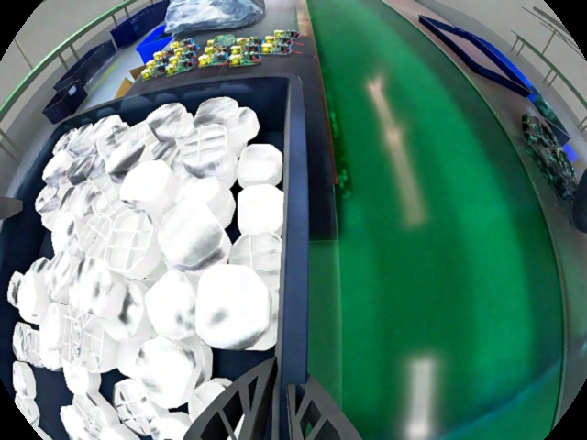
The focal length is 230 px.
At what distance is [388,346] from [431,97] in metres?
0.39

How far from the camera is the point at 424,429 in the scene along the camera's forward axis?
0.418 ft

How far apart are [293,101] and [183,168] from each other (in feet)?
0.34

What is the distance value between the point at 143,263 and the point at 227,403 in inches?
3.81

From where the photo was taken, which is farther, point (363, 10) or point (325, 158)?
point (363, 10)

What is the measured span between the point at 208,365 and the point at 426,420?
20.5 centimetres

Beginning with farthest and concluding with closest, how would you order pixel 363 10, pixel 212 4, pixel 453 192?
pixel 363 10 > pixel 212 4 > pixel 453 192

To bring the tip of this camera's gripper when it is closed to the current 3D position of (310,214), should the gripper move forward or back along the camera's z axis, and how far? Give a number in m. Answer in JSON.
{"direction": "forward", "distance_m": 0.115}

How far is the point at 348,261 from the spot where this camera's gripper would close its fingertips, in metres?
0.12

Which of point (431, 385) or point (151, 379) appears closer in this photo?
point (151, 379)

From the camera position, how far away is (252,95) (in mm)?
204

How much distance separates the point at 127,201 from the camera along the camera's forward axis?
0.450 feet

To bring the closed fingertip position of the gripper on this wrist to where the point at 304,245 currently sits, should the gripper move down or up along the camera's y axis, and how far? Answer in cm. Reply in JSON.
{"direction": "up", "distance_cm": 6.5}

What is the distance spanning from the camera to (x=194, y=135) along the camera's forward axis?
0.17m

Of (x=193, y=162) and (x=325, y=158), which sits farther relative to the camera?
(x=325, y=158)

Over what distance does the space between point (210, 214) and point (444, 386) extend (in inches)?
9.99

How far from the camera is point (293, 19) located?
1.499ft

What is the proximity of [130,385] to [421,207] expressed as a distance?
316 millimetres

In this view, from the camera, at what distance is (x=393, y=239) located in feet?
0.68

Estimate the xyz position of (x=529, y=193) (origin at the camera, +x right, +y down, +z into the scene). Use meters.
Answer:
(0.398, -0.044, 0.239)

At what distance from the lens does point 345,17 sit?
49.2cm

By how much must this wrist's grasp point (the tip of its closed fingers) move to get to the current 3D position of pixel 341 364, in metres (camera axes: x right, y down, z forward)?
(0.046, 0.042, 0.061)

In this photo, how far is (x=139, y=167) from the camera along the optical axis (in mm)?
152

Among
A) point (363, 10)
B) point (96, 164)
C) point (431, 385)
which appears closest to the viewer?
point (431, 385)

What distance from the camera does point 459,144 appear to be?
0.27 meters

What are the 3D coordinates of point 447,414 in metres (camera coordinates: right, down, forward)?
(0.151, 0.192, 0.131)

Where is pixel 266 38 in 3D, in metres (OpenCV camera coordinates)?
(-0.054, -0.361, 0.357)
